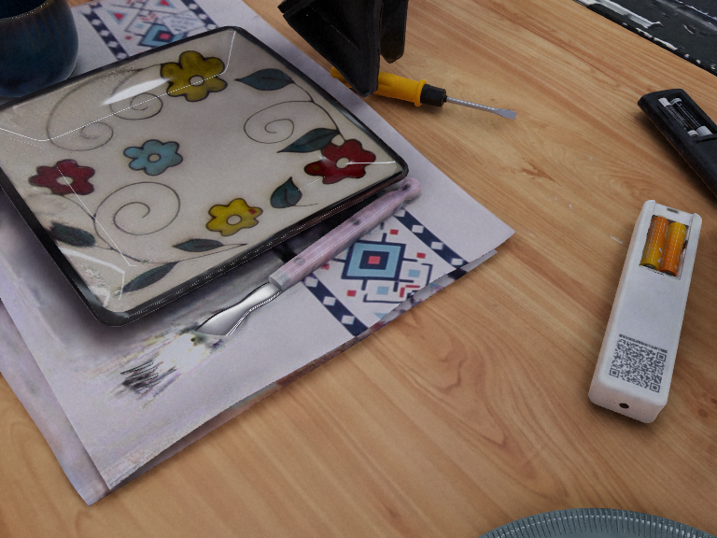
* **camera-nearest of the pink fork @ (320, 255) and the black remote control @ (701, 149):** the pink fork
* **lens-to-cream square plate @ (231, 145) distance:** 51.1 cm
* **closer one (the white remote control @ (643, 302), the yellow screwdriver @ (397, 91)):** the white remote control
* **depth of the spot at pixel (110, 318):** 39.8 cm
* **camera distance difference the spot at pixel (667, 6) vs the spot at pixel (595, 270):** 20.7 cm
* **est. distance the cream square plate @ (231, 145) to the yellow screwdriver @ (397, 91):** 13.2 cm
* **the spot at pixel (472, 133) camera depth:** 54.9 cm
